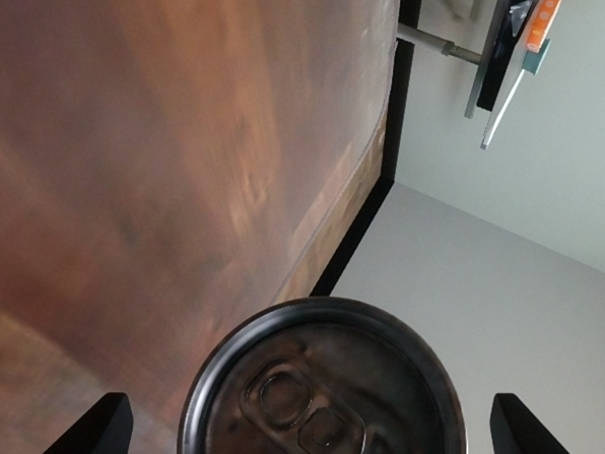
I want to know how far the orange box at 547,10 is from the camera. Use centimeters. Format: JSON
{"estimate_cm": 163.7}
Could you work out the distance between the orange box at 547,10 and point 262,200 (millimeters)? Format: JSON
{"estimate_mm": 1597}
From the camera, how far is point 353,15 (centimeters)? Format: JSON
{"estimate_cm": 35.3}
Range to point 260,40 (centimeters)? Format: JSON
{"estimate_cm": 26.3}
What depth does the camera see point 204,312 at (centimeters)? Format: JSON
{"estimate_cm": 34.5}
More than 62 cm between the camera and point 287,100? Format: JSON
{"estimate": false}
